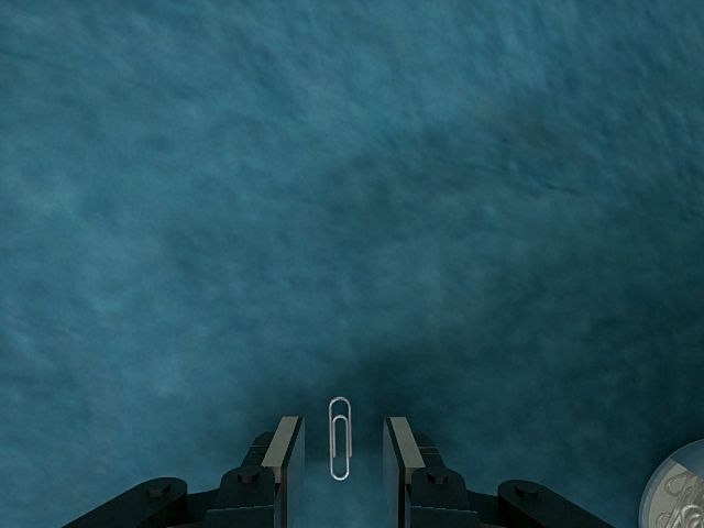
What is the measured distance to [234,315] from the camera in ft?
0.51

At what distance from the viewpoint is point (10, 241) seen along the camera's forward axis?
15.4 centimetres

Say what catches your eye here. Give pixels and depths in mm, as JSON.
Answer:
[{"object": "loose silver paperclip", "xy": [332, 437], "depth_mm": 157}]

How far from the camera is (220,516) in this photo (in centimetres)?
8.1

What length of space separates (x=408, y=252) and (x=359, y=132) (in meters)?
0.04

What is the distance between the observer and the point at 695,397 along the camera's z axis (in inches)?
6.27

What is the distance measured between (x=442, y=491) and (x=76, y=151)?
0.15 meters

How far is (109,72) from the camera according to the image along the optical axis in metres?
0.15

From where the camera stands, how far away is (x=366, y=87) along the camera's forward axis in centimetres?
15.4

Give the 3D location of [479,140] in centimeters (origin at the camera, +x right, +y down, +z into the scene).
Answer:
(4.3, -4.2, 15.5)

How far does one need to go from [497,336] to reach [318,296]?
0.206 feet

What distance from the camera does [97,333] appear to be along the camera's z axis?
15.6cm

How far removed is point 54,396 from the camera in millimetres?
156

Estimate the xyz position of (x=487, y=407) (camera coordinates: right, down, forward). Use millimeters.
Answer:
(47, 50, 158)

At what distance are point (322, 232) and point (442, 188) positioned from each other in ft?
0.14
